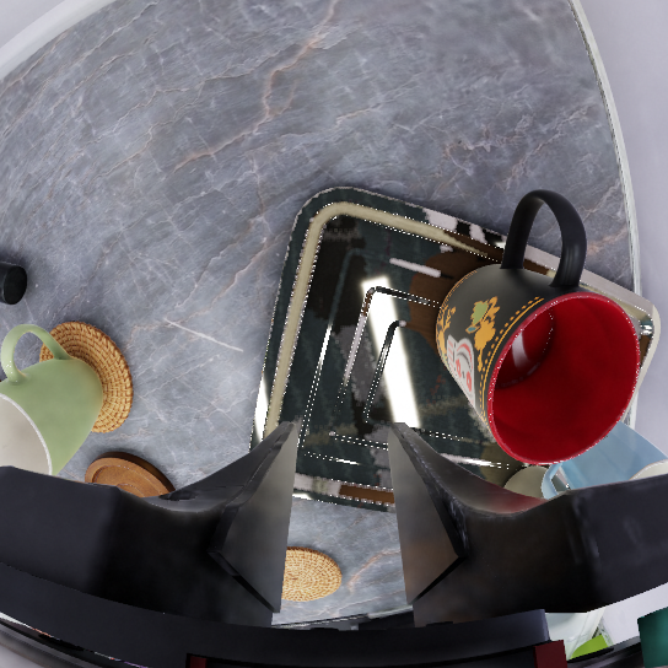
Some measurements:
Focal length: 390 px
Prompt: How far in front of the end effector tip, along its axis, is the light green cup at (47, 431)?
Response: 24 mm

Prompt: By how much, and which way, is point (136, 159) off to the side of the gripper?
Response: 156 mm left

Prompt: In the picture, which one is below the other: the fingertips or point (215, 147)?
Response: the fingertips

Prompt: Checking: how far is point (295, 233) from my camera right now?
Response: 254 mm

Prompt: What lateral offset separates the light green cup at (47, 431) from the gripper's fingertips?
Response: 198 mm left

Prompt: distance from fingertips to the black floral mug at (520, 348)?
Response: 203 mm

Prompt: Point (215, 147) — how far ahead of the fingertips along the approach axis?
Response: 195 mm

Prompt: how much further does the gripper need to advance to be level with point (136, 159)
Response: 194 mm

